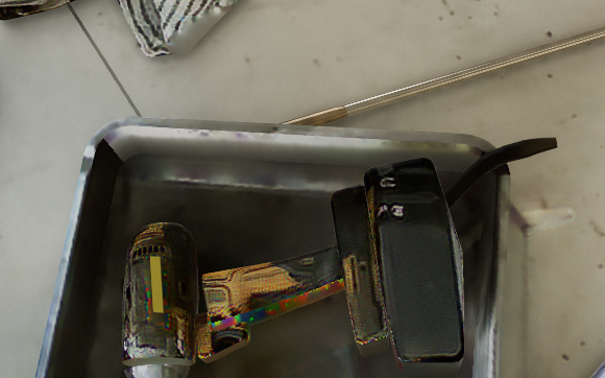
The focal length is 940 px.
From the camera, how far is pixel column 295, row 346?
72.1 centimeters.
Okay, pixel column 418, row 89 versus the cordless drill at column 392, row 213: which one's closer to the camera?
The cordless drill at column 392, row 213.
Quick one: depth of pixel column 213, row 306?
67.5 centimeters.
